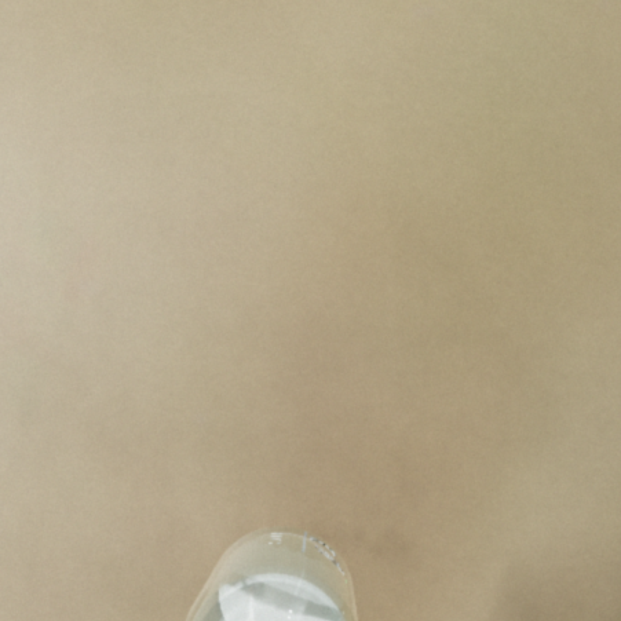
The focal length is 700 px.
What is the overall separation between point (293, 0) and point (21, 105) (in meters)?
0.120

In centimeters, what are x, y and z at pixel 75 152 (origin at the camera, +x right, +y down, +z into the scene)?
(-9.3, -6.6, 26.8)

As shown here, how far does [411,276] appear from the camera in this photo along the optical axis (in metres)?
0.265

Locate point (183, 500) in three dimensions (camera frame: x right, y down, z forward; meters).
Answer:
(-0.048, 0.072, 0.254)

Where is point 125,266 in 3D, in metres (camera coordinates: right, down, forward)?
(-0.071, -0.018, 0.263)

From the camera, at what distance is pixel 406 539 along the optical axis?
254mm

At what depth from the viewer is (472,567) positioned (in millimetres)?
254

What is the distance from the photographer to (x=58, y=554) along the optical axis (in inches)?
9.89

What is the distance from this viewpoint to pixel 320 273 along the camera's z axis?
264 mm

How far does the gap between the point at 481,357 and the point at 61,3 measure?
23.1cm

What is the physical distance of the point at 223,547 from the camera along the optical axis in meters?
0.253

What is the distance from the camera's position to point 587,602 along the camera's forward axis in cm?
25.3

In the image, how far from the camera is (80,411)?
0.257 meters

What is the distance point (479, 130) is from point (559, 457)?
0.134 m

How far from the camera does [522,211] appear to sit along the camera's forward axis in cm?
26.8
